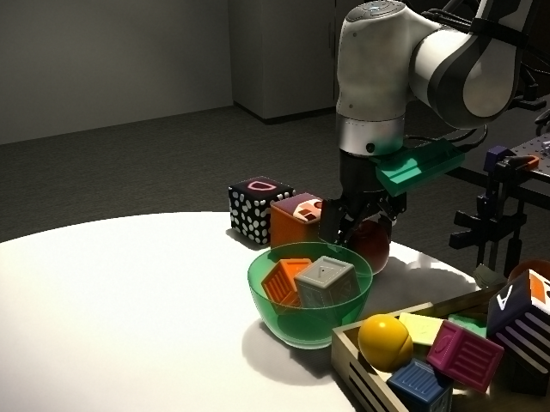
Quick one: the point at (470, 38) or the point at (254, 202), which is farther out from the camera? Use a full sentence.
Answer: Looking at the point at (254, 202) and the point at (470, 38), the one further back is the point at (254, 202).
Am I right that the point at (213, 324) is closer to the camera than the yellow orange fruit at (380, 334), or not?
Answer: No.
The magenta cube at (455, 343) from the yellow orange fruit at (380, 334), distance? Use a full sentence.
Answer: A straight line from the magenta cube at (455, 343) to the yellow orange fruit at (380, 334) would be 7.5cm long.
What's the 3D distance the point at (254, 202) to the point at (213, 324)? Use a full sentence.
Answer: The 3D distance between the point at (254, 202) and the point at (213, 324) comes to 22.4cm.
Check: the magenta cube at (455, 343) nearer than 50cm to camera?
Answer: No.
